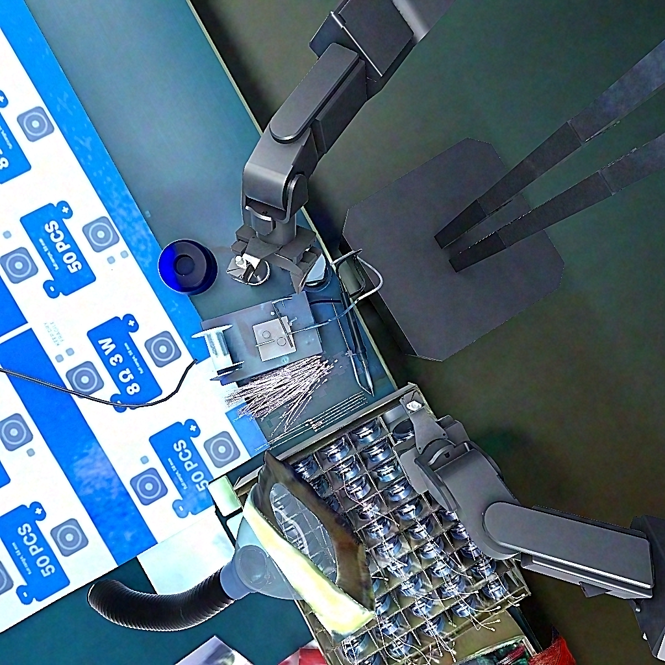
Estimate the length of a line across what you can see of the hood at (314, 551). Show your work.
Actual size ≈ 22.2 cm
Opposite edges: (240, 520), (370, 575)
Size in the image = √((370 - 240)² + (575 - 520)²) = 141 px
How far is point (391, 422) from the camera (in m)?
0.786
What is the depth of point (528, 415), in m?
1.571
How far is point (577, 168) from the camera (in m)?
1.600
